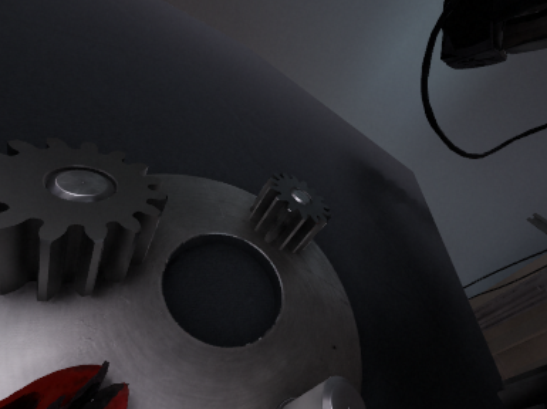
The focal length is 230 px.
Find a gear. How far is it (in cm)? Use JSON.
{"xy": [61, 243], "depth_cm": 5.4}
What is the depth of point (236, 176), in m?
0.175
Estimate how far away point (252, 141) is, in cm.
24.3
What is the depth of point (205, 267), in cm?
10.4
